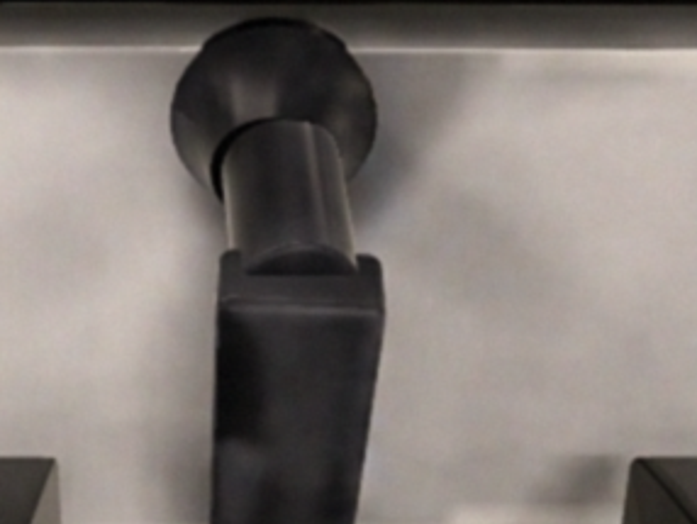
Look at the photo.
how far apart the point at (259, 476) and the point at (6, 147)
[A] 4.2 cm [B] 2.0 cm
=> A
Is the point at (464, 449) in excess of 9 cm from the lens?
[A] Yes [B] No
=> A
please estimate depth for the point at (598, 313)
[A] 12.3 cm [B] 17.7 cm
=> A
